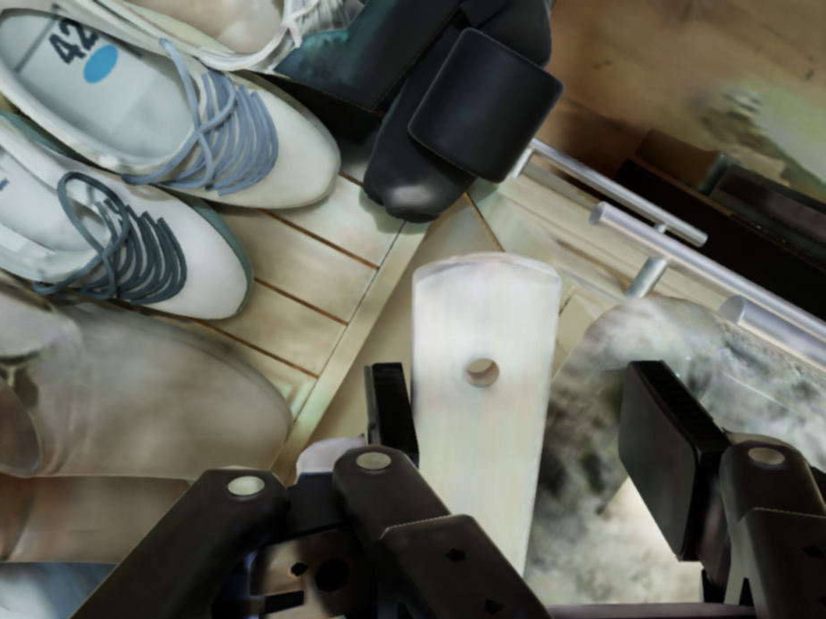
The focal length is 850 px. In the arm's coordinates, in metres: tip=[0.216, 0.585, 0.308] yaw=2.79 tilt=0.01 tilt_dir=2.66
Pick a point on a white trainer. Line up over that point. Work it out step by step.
White trainer: at (56, 79)
Spot straight below the gripper: (398, 134)
Gap right in the image ~ -0.204 m
Gap up in the image ~ 0.031 m
Image right, in the arm's axes = (cos(yaw), sin(yaw)) = (cos(2.79), sin(2.79)) = (-0.939, 0.344)
Image up, in the arm's axes = (-sin(yaw), cos(yaw)) = (-0.344, -0.939)
Move = gap right * image right + gap up * image up = -0.204 * (-0.939, 0.344) + 0.031 * (-0.344, -0.939) = (0.181, -0.099) m
Goal = tip + move = (0.216, 0.585) + (0.181, -0.099) = (0.397, 0.486) m
Distance to move = sqrt(0.181**2 + (-0.099)**2) = 0.206 m
Lined up to begin with (within 0.02 m)? 0.206 >= 0.02, so no
